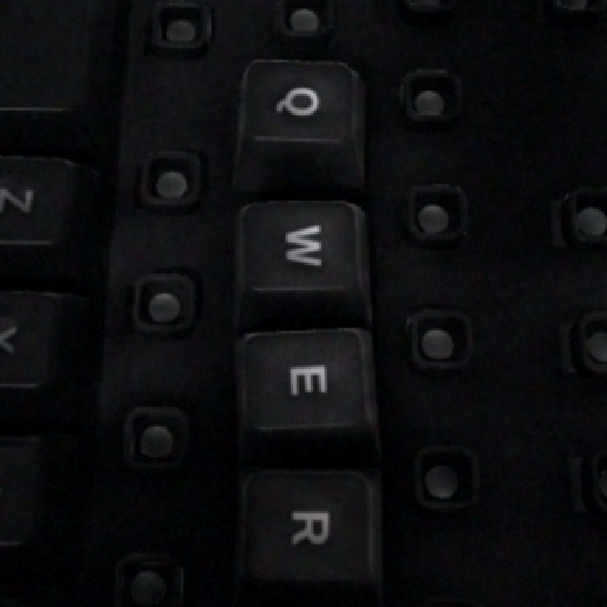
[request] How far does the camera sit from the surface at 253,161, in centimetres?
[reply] 13.9 cm
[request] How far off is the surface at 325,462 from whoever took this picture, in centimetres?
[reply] 12.8 cm
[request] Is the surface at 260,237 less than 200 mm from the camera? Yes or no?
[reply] yes
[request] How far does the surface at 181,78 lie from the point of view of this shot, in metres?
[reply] 0.156 m
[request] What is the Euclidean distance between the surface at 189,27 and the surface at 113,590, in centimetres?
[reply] 8.5 cm
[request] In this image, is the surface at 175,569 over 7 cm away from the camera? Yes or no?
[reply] yes
